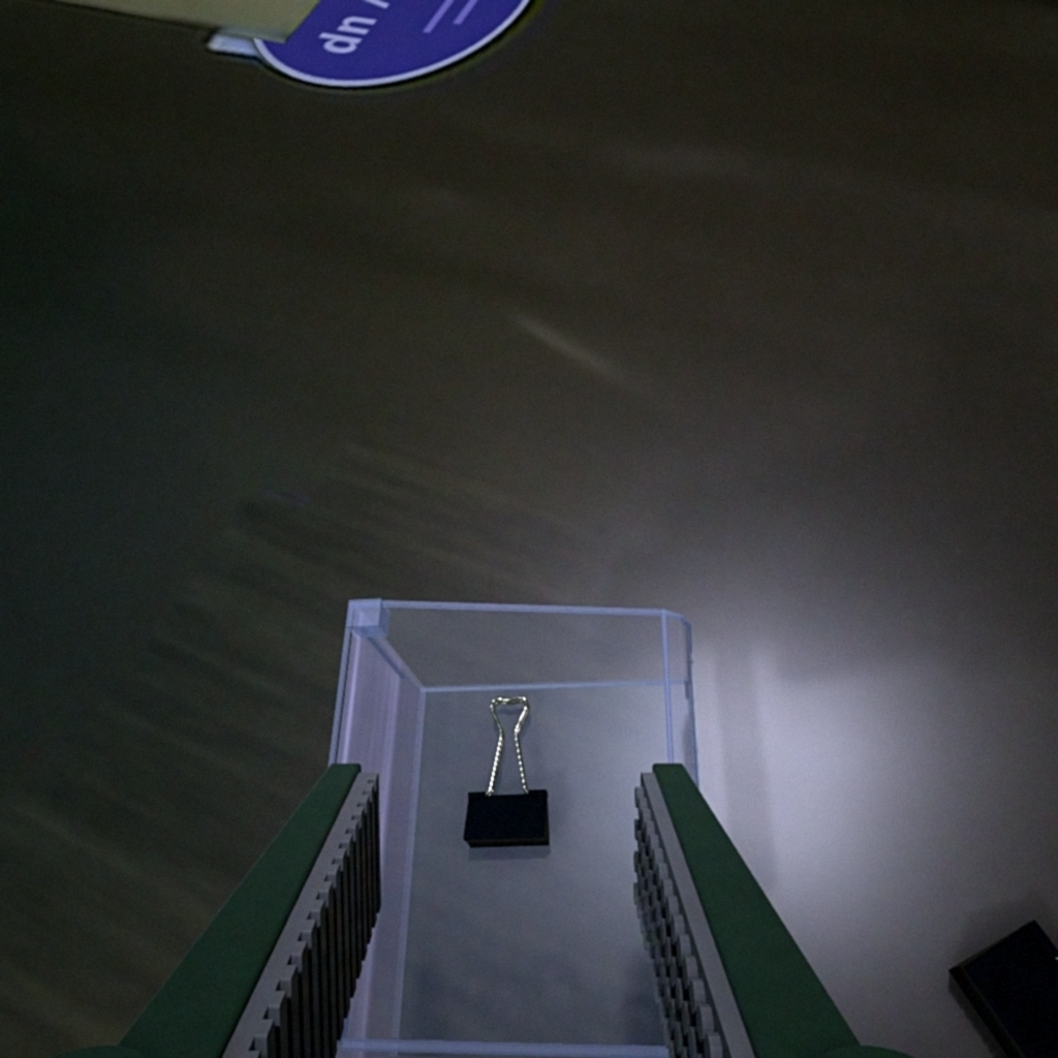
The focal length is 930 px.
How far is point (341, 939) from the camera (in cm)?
11.4
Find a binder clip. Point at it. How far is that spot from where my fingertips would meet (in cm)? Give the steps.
Where the fingertips would meet: pixel (506, 840), depth ≈ 14.4 cm
Binder clip: pixel (502, 822), depth ≈ 21.6 cm
Ahead = object depth - fingertip depth = 21.6 - 14.4 = 7.2 cm
Right of the fingertips ≈ -0.3 cm
Down from the fingertips ≈ 2.0 cm
Straight-line distance = sqrt(ahead^2 + right^2 + down^2) = sqrt(7.2^2 + (-0.3)^2 + 2.0^2) = 7.5 cm
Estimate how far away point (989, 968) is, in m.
0.184
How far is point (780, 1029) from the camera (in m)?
0.081
